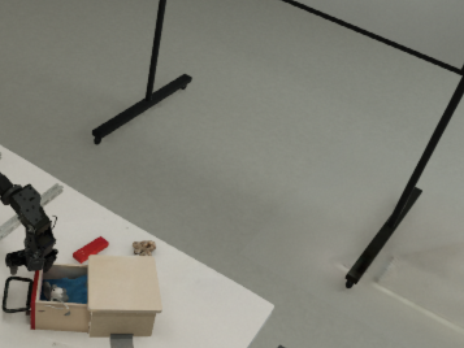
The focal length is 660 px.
How far is the drawer at (47, 320) from me, looking through this camera?
Answer: Estimated at 4 ft.
The wooden cabinet is how far from the camera?
Answer: Close to 4 ft.
